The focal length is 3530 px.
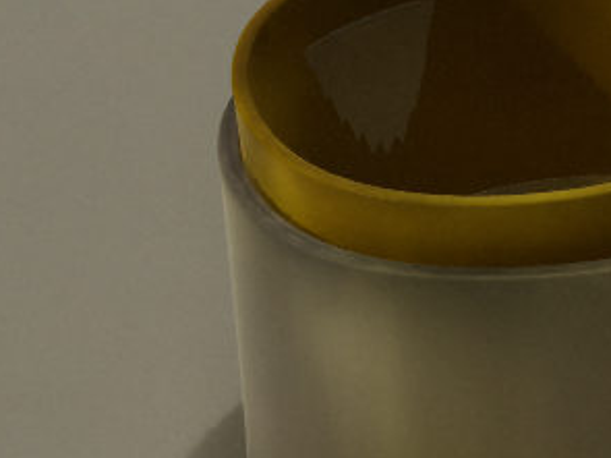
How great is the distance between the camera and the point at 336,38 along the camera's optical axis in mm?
443

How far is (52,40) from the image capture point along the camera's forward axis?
0.54 meters

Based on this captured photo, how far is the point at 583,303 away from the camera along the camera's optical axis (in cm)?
38.7

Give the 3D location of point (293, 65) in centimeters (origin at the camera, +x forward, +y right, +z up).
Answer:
(43.8, -0.2, 2.0)

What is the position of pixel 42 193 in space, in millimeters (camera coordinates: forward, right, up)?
(503, -37, 5)

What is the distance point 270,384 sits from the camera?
41.5cm

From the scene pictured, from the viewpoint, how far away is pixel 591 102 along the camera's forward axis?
1.511 ft

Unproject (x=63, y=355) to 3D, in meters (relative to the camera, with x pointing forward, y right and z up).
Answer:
(0.466, -0.032, -0.017)

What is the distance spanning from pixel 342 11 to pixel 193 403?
5.4cm

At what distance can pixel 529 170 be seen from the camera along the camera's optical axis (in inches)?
18.37

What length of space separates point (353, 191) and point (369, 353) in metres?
0.02

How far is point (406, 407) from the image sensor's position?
15.69 inches

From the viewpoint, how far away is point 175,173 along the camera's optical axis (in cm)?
50.4

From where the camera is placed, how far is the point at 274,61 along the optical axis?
17.05 inches
